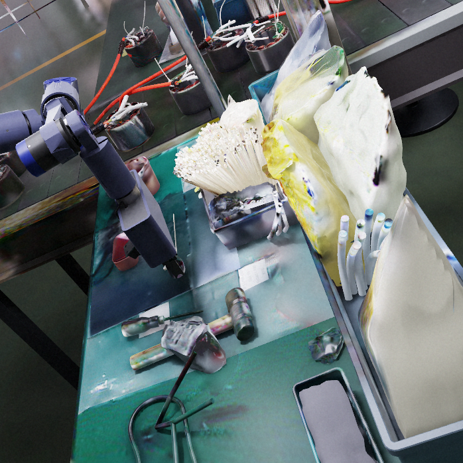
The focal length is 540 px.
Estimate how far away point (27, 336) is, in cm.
176.4
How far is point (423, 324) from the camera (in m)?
0.557
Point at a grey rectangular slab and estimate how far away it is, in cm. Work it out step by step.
Pixel: (330, 408)
Endpoints: (313, 437), (357, 419)
Size in the image = √((357 - 313)² + (437 - 419)²) = 48 px
Physical size ≈ 5.4 cm
Distance from the camera = focal length × physical size / size in the image = 540 × 5.4 / 48 = 60.8 cm
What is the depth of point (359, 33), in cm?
133.9
